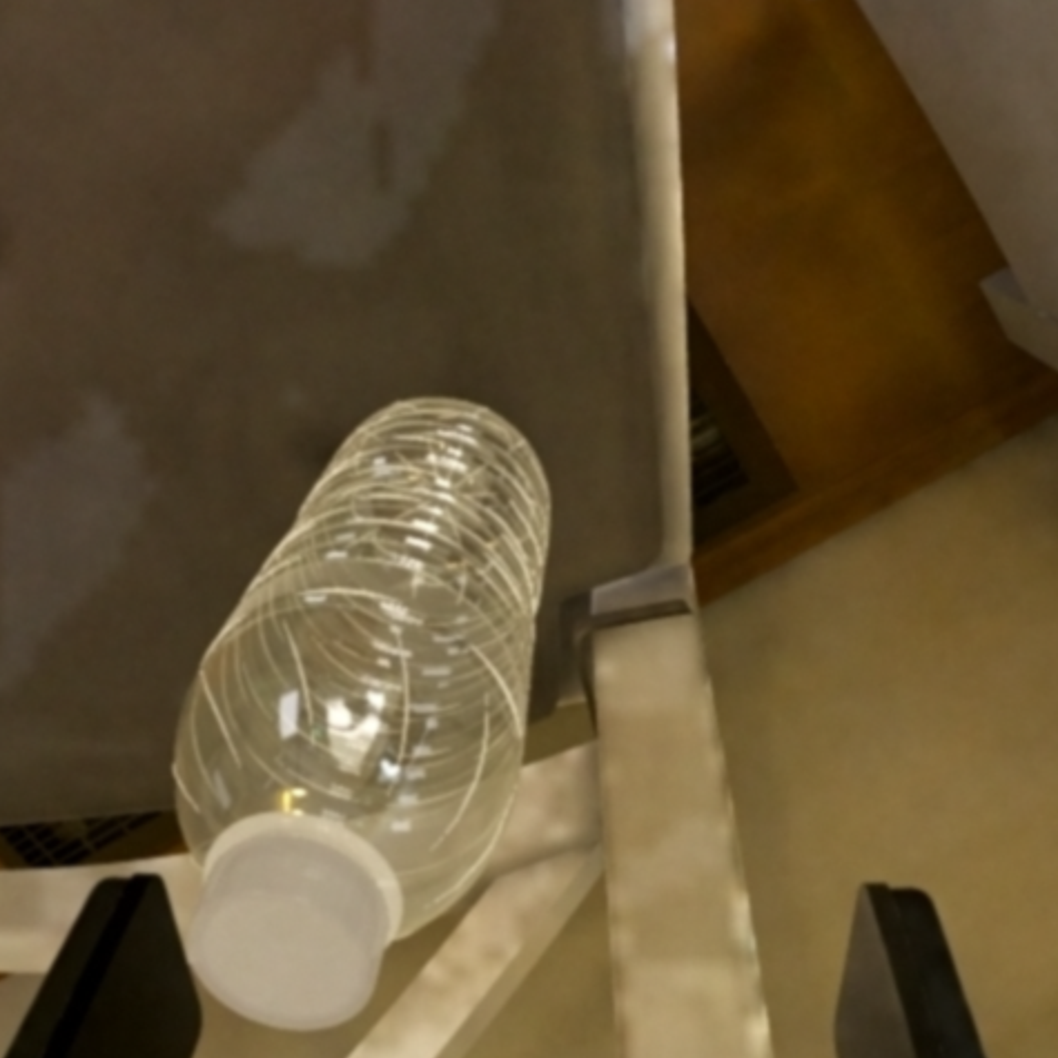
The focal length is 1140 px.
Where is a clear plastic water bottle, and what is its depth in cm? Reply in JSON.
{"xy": [406, 578], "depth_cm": 20.3}
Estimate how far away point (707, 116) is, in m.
0.732
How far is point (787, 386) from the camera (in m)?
0.817
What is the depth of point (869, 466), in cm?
83.9
